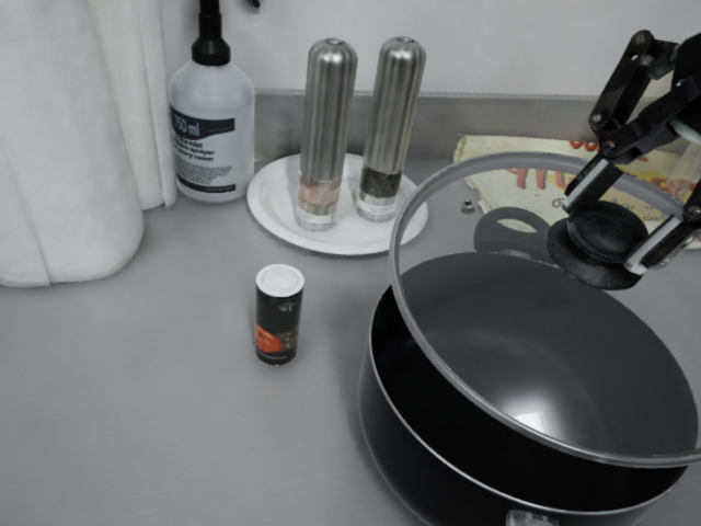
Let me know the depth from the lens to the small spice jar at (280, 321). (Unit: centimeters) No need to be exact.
47cm

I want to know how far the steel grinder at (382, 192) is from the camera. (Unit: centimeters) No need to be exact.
67cm

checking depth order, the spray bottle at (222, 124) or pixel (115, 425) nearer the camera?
pixel (115, 425)

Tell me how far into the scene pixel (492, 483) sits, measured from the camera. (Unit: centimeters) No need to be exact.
44cm

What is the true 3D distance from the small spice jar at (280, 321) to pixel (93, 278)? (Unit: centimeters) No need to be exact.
23cm

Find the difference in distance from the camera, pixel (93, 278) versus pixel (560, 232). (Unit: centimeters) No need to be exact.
22cm

